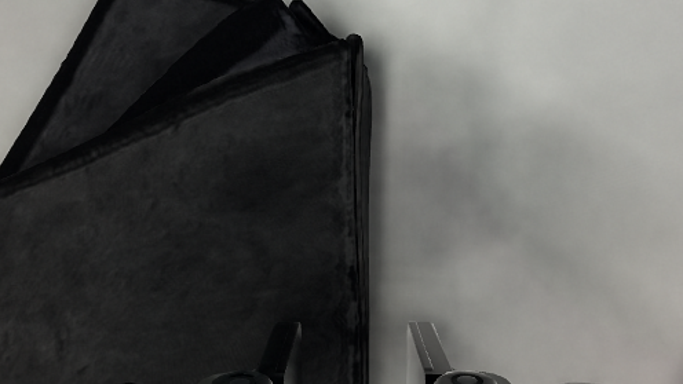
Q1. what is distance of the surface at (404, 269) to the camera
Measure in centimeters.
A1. 21cm

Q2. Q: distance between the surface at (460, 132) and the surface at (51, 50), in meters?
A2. 0.16m

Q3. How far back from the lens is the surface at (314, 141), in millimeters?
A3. 193mm

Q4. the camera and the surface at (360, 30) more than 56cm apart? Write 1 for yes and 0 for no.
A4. 0

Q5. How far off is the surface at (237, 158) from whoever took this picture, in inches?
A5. 7in

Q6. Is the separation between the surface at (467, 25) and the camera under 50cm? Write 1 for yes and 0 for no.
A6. 1

